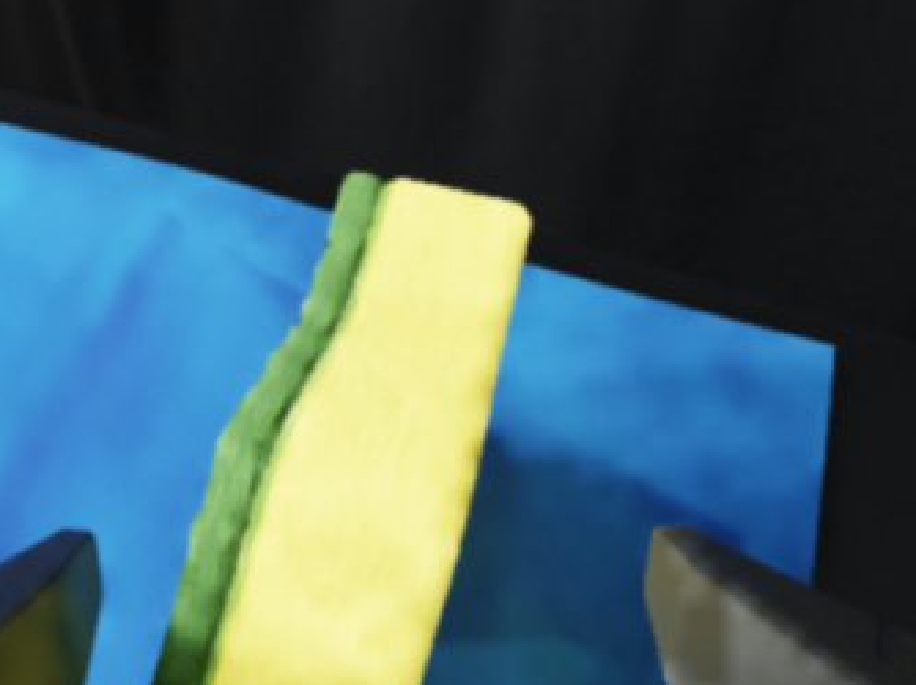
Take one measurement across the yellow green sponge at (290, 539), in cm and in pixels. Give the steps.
Physical size ≈ 2.9 cm
Edges: (200, 512), (449, 586)
Size in pixels = √((449 - 200)² + (586 - 512)²) = 260 px
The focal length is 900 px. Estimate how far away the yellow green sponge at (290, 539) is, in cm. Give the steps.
Depth = focal length × physical size / size in pixels = 900 × 2.9 / 260 = 10.0 cm
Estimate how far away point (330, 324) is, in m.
0.127
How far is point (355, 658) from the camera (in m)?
0.091
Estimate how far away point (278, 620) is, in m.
0.093
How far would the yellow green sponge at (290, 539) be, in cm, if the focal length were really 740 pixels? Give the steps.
Depth = focal length × physical size / size in pixels = 740 × 2.9 / 260 = 8.3 cm
